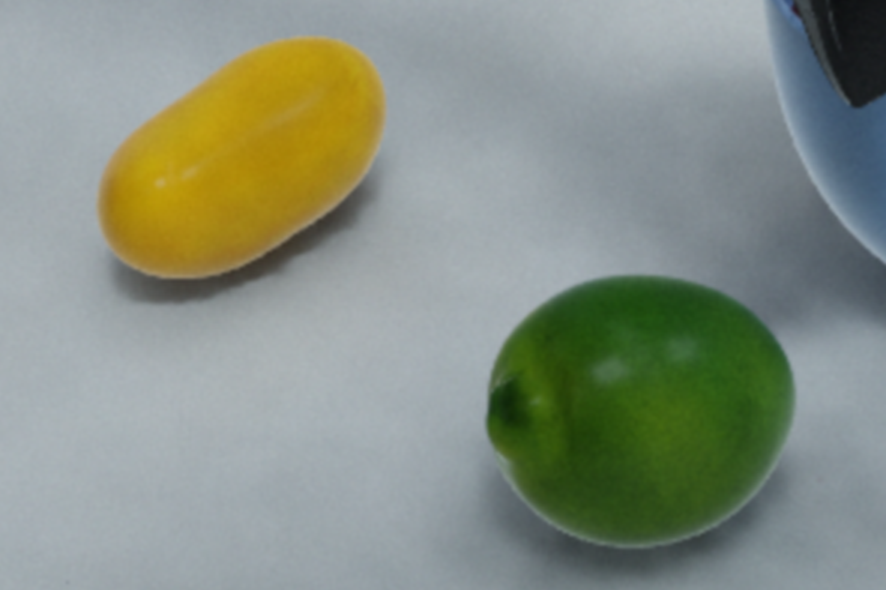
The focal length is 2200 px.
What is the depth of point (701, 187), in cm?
73.9
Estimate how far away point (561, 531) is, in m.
0.570
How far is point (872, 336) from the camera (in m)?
0.660
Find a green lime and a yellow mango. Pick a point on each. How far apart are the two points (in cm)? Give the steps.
Green lime: pixel (680, 366), depth: about 53.1 cm
Yellow mango: pixel (175, 169), depth: about 62.7 cm
Gap across the image: about 15.2 cm
Depth gap = 62.7 - 53.1 = 9.6 cm
Distance = sqrt(gap across the image^2 + depth gap^2) = sqrt(15.2^2 + 9.6^2) = 18.0 cm
